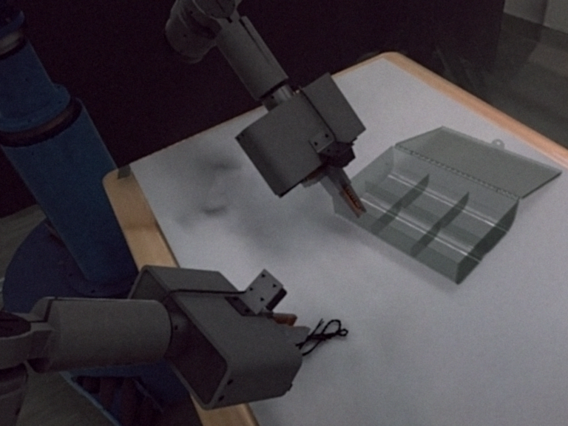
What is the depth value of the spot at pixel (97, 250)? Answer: 1.041 m.
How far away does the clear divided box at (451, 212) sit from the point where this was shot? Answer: 0.618 m.
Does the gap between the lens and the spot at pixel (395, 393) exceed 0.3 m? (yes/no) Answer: Yes.
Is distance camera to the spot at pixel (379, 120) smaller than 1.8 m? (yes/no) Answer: Yes.
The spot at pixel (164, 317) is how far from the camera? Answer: 0.372 m.
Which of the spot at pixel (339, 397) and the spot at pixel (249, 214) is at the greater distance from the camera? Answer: The spot at pixel (249, 214).
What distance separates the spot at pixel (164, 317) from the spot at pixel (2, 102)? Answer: 0.650 m.
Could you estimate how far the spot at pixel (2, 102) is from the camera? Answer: 0.836 m.
